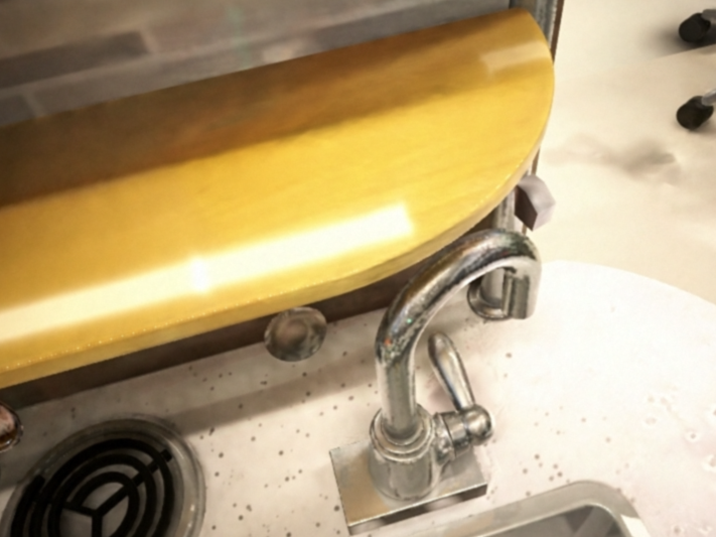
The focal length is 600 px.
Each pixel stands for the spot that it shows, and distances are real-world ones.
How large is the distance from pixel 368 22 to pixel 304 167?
9.2 cm

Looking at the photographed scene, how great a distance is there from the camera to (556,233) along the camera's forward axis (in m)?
1.26

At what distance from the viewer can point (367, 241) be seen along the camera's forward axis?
0.651 ft

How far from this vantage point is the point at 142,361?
453mm

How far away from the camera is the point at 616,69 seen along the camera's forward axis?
1608 millimetres

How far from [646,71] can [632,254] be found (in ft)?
2.18

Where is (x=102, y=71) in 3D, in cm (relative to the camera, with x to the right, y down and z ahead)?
(-11.1, -8.5, 25.9)

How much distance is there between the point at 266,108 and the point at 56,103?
0.10 metres

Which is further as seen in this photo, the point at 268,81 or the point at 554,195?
the point at 554,195

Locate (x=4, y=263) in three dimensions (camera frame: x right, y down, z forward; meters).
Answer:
(-0.123, -0.002, 0.209)

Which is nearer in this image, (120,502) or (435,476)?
(435,476)

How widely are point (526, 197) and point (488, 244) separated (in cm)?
9.4

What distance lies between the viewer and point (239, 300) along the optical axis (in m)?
0.19

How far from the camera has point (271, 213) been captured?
0.694 ft

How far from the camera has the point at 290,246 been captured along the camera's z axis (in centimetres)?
20.0

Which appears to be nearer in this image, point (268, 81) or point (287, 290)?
point (287, 290)

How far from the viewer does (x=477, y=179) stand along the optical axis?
21.2cm
